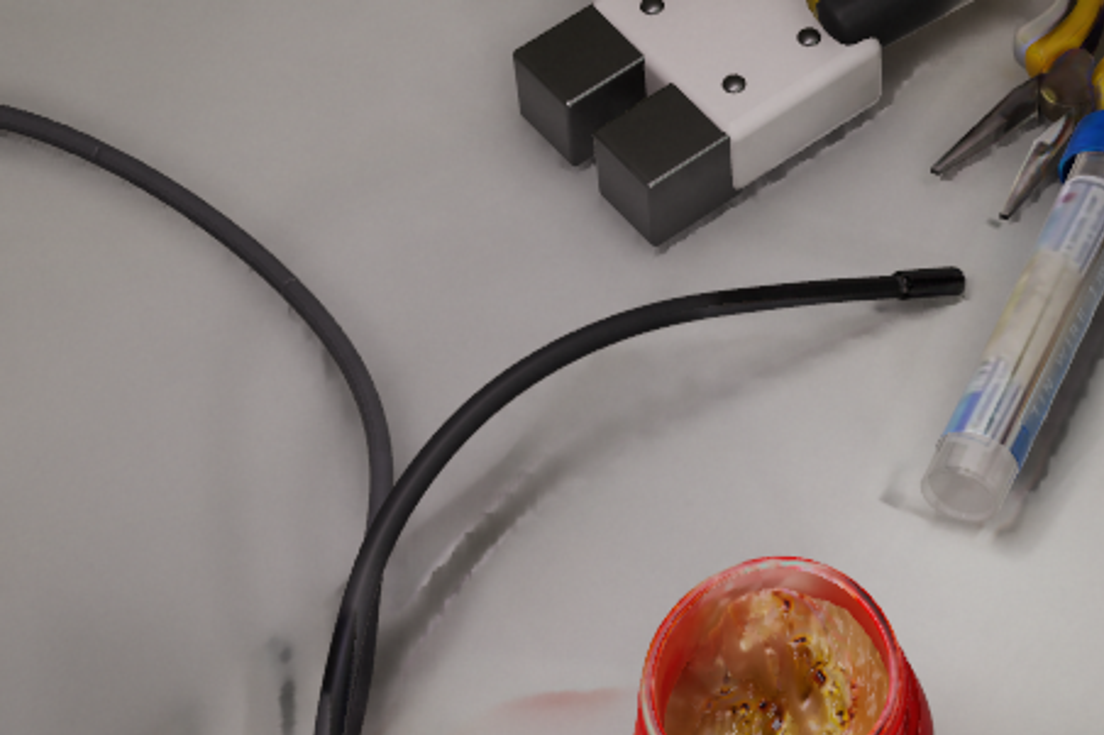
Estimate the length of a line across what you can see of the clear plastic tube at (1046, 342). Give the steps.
Physical size: about 1.7 cm
Opposite edges: (998, 319), (1074, 356)
Apparent size = sqrt((1074 - 998)^2 + (356 - 319)^2) = 85 px
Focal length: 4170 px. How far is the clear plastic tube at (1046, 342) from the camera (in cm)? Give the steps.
Distance = focal length * physical size / apparent size = 4170 * 1.7 / 85 = 83.4 cm
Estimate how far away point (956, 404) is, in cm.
85.2
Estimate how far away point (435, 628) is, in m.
0.826
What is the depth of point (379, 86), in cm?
90.0
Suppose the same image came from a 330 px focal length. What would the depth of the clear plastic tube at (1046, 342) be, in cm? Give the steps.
Distance = focal length * physical size / apparent size = 330 * 1.7 / 85 = 6.6 cm
